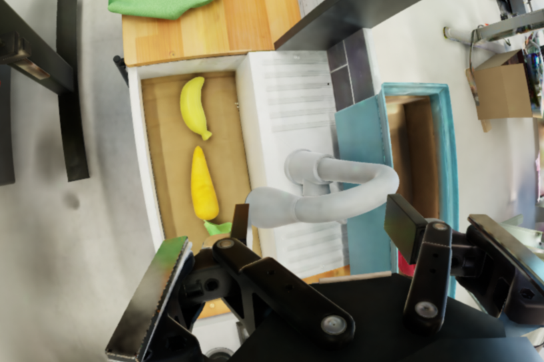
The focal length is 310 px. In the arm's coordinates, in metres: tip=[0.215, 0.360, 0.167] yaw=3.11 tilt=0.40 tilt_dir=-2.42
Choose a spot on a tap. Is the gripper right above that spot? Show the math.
Tap: pixel (375, 189)
Where the gripper would land: (266, 189)
Offset right in the image ≈ 0.057 m
Offset up in the image ≈ 0.002 m
Image right, in the arm's axes = (cos(yaw), sin(yaw)) = (cos(3.11), sin(3.11)) = (-1.000, 0.032)
Image up, in the arm's axes = (-sin(yaw), cos(yaw)) = (-0.032, -1.000)
Move = offset right × image right + offset up × image up = 0.057 × (-1.000, 0.032) + 0.002 × (-0.032, -1.000) = (-0.057, 0.000) m
Goal = tip + move = (0.215, 0.360) + (-0.057, 0.000) = (0.158, 0.360) m
Distance to move = √((-0.057)² + 0.000²) = 0.057 m
Lined up (within 0.02 m)? 0.057 ≥ 0.02, so no
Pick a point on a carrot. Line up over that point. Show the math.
Carrot: pixel (211, 211)
Where the gripper would land: (266, 189)
Offset right in the image ≈ -0.027 m
Offset up in the image ≈ -0.046 m
Image right, in the arm's axes = (cos(yaw), sin(yaw)) = (cos(3.11), sin(3.11)) = (-1.000, 0.032)
Image up, in the arm's axes = (-sin(yaw), cos(yaw)) = (-0.032, -1.000)
Move = offset right × image right + offset up × image up = -0.027 × (-1.000, 0.032) + (-0.046) × (-0.032, -1.000) = (0.028, 0.045) m
Goal = tip + move = (0.215, 0.360) + (0.028, 0.045) = (0.243, 0.405) m
Distance to move = √(0.028² + 0.045²) = 0.053 m
Lined up before moving (within 0.02 m)? 0.053 ≥ 0.02, so no
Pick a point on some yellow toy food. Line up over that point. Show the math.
Yellow toy food: pixel (196, 123)
Where the gripper would land: (266, 189)
Offset right in the image ≈ -0.038 m
Offset up in the image ≈ 0.081 m
Image right, in the arm's axes = (cos(yaw), sin(yaw)) = (cos(3.11), sin(3.11)) = (-1.000, 0.032)
Image up, in the arm's axes = (-sin(yaw), cos(yaw)) = (-0.032, -1.000)
Move = offset right × image right + offset up × image up = -0.038 × (-1.000, 0.032) + 0.081 × (-0.032, -1.000) = (0.035, -0.082) m
Goal = tip + move = (0.215, 0.360) + (0.035, -0.082) = (0.250, 0.278) m
Distance to move = √(0.035² + (-0.082)²) = 0.089 m
Lined up before moving (within 0.02 m)? 0.089 ≥ 0.02, so no
